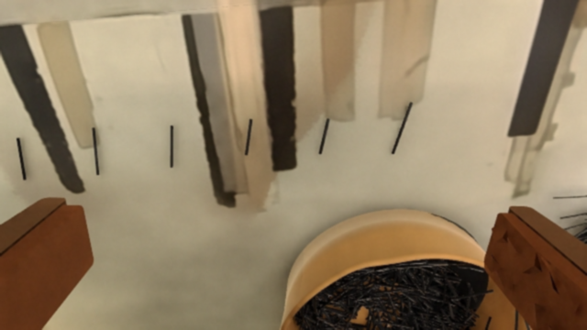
- How far ahead of the fingertips is the tan bowl at (319, 262), measured along the gripper's pointing direction?
Options: 1.3 in | 2.9 in | 2.0 in | 4.3 in
- 4.3 in
- How far apart are the fingertips and pixel (410, 218)?
Options: 6.1 in | 4.1 in
- 6.1 in
- How much does the wrist need to advance for the fingertips to be even with pixel (281, 76)?
Options: 16.6 in | 2.6 in | 4.8 in | 9.0 in
- 4.8 in
- I need to point straight at the tan bowl at (319, 262). How much left/right, how much up/down?
Options: right 0.7 in / up 3.4 in | right 0.7 in / down 3.4 in
- right 0.7 in / down 3.4 in
- Would the hand remain short of pixel (201, 212) following a 11 in forward move along its axis?
Options: No | Yes
- No
- Operator question: how far should I jog the arm left/right and up/down to center on pixel (281, 76) in inches?
- Left 0.1 in / up 0.5 in
- am i left of pixel (201, 212)
Options: Yes | No
- No
